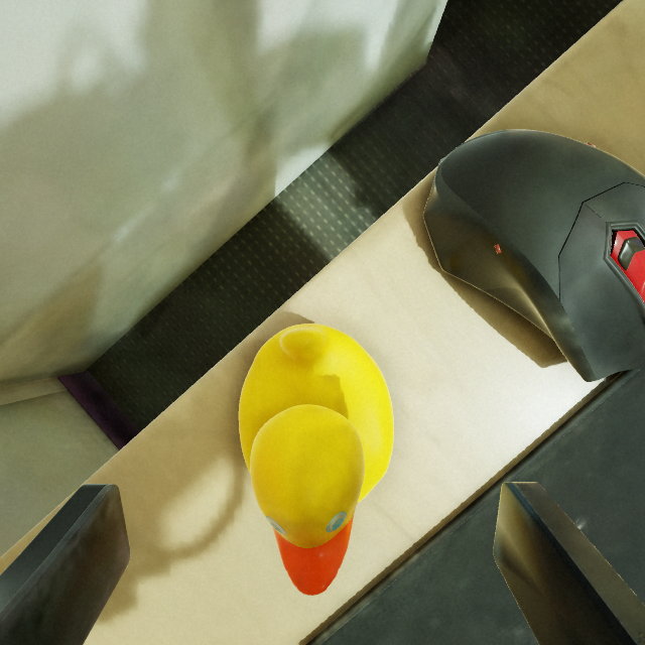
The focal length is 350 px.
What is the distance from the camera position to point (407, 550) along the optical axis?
0.152 m

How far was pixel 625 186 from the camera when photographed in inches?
4.60

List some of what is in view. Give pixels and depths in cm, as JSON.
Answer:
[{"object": "black mouse", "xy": [505, 237], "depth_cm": 12.2}, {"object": "yellow rubber duck", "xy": [335, 440], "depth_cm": 9.4}]

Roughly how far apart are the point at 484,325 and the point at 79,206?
0.543 m

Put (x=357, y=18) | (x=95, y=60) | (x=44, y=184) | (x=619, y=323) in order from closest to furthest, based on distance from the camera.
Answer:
(x=619, y=323)
(x=95, y=60)
(x=44, y=184)
(x=357, y=18)

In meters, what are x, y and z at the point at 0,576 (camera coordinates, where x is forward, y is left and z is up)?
(0.054, 0.050, -0.040)

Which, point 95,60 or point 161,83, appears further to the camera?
point 161,83

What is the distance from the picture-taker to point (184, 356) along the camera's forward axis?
926 millimetres

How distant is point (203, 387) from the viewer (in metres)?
0.154

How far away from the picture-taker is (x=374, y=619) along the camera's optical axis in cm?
14.9

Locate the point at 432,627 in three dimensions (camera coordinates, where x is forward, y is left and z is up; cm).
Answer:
(14.8, -4.7, -13.0)

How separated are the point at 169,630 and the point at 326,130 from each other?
907 mm

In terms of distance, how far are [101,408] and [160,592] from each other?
881 mm

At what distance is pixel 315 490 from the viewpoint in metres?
0.086

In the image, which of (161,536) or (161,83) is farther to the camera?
(161,83)

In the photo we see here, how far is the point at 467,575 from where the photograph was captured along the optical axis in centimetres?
14.8

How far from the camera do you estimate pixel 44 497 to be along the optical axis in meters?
0.610

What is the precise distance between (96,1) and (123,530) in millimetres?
433
